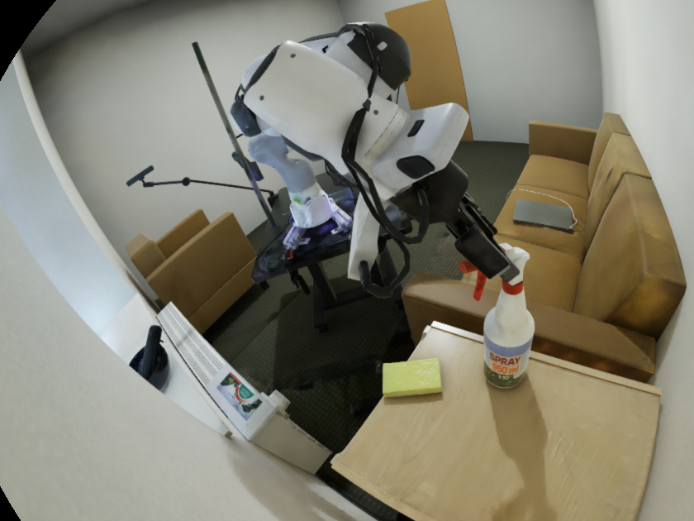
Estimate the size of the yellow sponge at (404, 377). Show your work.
Real size: about 11.6 cm
Opposite edges: (382, 380), (440, 374)
Size in the image = sqrt((440 - 382)^2 + (380 - 374)^2) = 58 px
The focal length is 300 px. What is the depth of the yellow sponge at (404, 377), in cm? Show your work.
Depth = focal length * real size / size in the image = 300 * 11.6 / 58 = 60.0 cm
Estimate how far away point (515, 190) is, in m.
1.558
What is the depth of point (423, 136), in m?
0.207
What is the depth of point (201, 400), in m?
0.602
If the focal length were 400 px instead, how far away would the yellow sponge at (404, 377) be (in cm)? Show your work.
Depth = focal length * real size / size in the image = 400 * 11.6 / 58 = 80.0 cm
